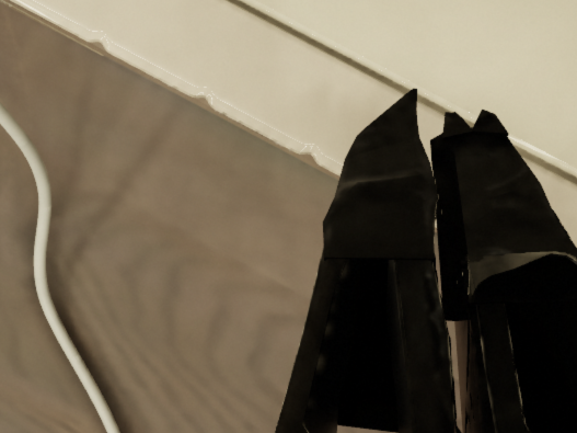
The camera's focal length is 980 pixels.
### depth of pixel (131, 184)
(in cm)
61.2 cm

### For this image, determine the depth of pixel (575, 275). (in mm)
89 mm

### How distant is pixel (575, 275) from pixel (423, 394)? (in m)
0.021 m

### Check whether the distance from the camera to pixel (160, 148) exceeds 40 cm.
yes

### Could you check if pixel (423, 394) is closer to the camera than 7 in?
yes

